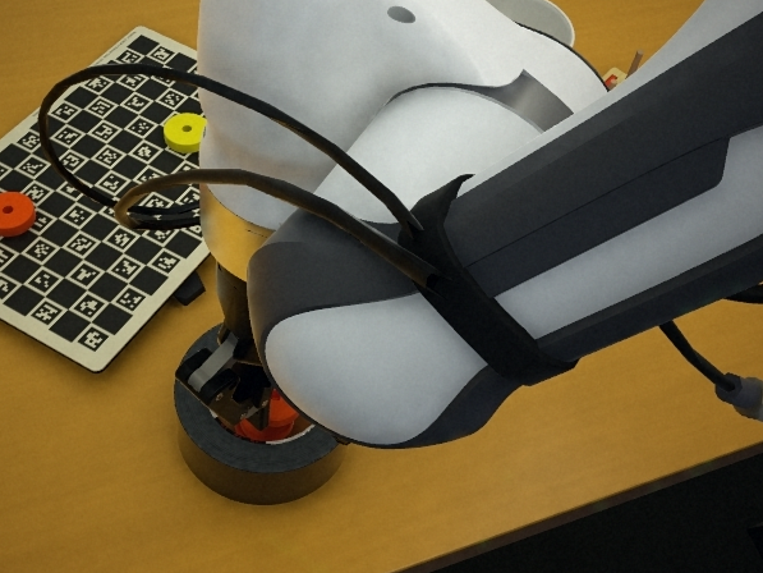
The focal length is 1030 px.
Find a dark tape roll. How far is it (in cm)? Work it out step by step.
Location: (284, 463)
Endpoints: (176, 430), (328, 480)
Span in the image = sqrt((328 - 176)^2 + (480 - 430)^2) = 160 px
Actual span ≈ 10.2 cm
Depth = focal length * actual span / span in the image = 1030 * 10.2 / 160 = 65.7 cm
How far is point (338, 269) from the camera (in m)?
0.322
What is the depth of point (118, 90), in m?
0.843
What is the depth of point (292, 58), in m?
0.374
